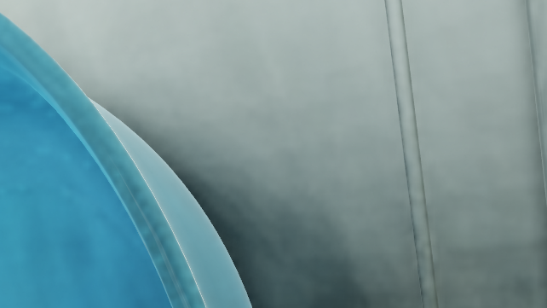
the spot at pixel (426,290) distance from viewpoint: 84 millimetres
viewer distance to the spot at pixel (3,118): 89 millimetres
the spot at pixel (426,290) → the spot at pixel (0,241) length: 70 millimetres
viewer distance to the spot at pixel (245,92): 95 millimetres
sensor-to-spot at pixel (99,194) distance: 87 millimetres
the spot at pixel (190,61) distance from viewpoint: 99 millimetres
